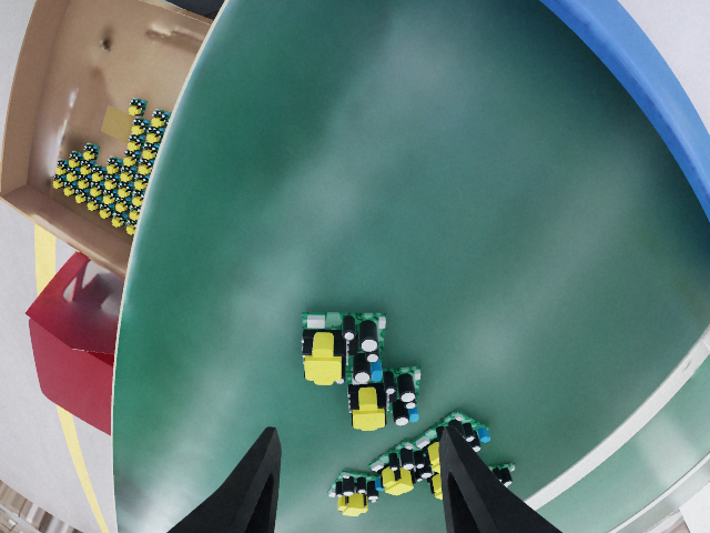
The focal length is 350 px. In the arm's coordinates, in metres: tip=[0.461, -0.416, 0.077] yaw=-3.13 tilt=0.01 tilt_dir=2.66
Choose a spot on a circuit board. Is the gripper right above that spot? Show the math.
Circuit board: pixel (405, 390)
Spot straight below the gripper: (357, 345)
Error right in the picture ≈ 0.022 m
Error up in the picture ≈ -0.018 m
Picture right, in the arm's axes = (cos(yaw), sin(yaw)) = (cos(-3.13), sin(-3.13)) = (-1.000, -0.012)
Picture up, in the arm's axes = (-sin(yaw), cos(yaw)) = (0.012, -1.000)
Move = error right × picture right + error up × picture up = 0.022 × (-1.000, -0.012) + (-0.018) × (0.012, -1.000) = (-0.022, 0.018) m
Target = tip + move = (0.461, -0.416) + (-0.022, 0.018) = (0.439, -0.398) m
Distance to move = √((-0.022)² + 0.018²) = 0.028 m
Lined up (within 0.02 m)? 0.028 ≥ 0.02, so no
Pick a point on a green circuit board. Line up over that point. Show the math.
Green circuit board: pixel (362, 343)
Spot straight below the gripper: (357, 345)
Error right in the picture ≈ 0.002 m
Error up in the picture ≈ 0.011 m
Picture right, in the arm's axes = (cos(yaw), sin(yaw)) = (cos(-3.13), sin(-3.13)) = (-1.000, -0.012)
Picture up, in the arm's axes = (-sin(yaw), cos(yaw)) = (0.012, -1.000)
Move = error right × picture right + error up × picture up = 0.002 × (-1.000, -0.012) + 0.011 × (0.012, -1.000) = (-0.002, -0.011) m
Target = tip + move = (0.461, -0.416) + (-0.002, -0.011) = (0.459, -0.427) m
Distance to move = √((-0.002)² + (-0.011)²) = 0.011 m
Lined up before the move (within 0.02 m)? 0.011 < 0.02, so yes
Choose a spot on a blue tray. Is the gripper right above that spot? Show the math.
Blue tray: pixel (657, 98)
Spot straight below the gripper: (357, 345)
Error right in the picture ≈ 0.091 m
Error up in the picture ≈ 0.114 m
Picture right, in the arm's axes = (cos(yaw), sin(yaw)) = (cos(-3.13), sin(-3.13)) = (-1.000, -0.012)
Picture up, in the arm's axes = (-sin(yaw), cos(yaw)) = (0.012, -1.000)
Move = error right × picture right + error up × picture up = 0.091 × (-1.000, -0.012) + 0.114 × (0.012, -1.000) = (-0.090, -0.115) m
Target = tip + move = (0.461, -0.416) + (-0.090, -0.115) = (0.371, -0.531) m
Distance to move = √((-0.090)² + (-0.115)²) = 0.146 m
Lined up (within 0.02 m)? 0.146 ≥ 0.02, so no
